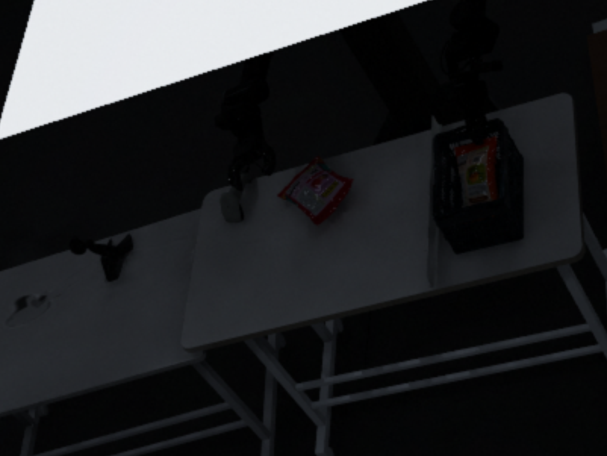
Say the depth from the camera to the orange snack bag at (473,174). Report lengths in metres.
around 3.83 meters
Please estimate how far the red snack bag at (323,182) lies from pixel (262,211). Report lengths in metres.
around 0.24 meters
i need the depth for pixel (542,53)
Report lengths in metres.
around 5.36 meters
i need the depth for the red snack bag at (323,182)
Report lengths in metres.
around 4.24 meters
